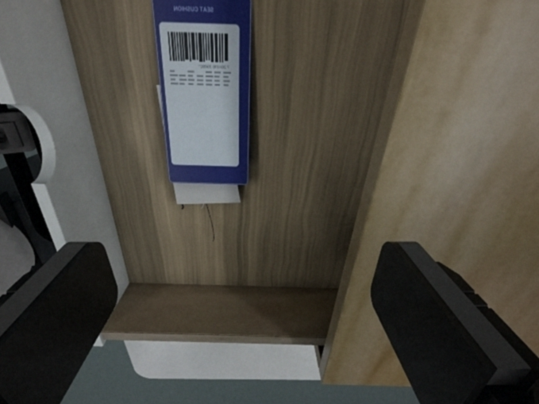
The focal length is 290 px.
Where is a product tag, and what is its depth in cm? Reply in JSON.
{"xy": [206, 42], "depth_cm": 16.7}
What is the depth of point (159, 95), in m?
0.180
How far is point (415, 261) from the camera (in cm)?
6.4
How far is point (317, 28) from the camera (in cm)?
16.7
